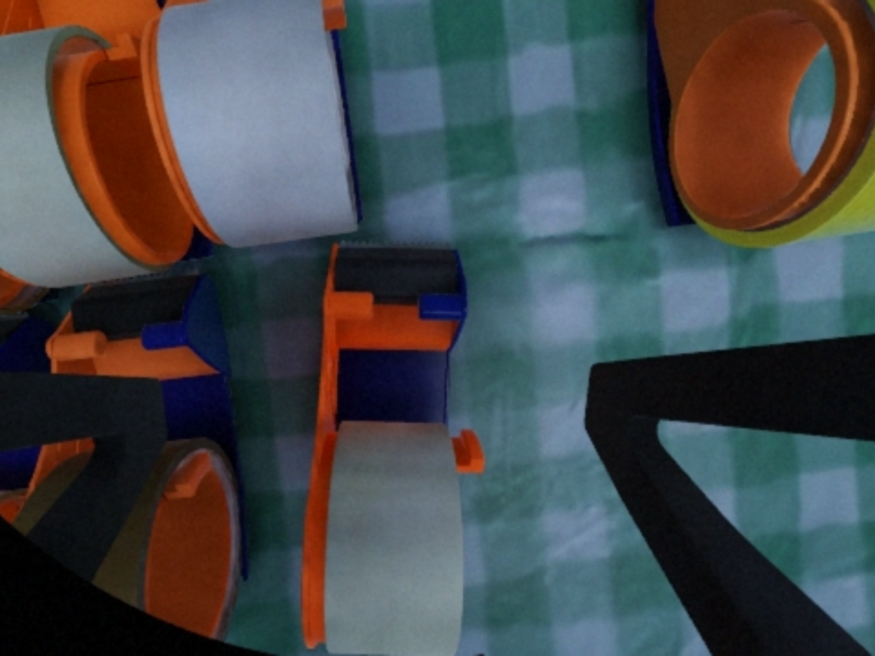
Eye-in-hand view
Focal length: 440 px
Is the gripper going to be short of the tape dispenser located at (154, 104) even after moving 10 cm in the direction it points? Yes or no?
No.

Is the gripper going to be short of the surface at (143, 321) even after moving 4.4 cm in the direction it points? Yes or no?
Yes.

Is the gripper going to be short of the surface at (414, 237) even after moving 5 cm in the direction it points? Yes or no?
Yes.

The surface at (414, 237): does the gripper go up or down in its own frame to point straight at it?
Up.

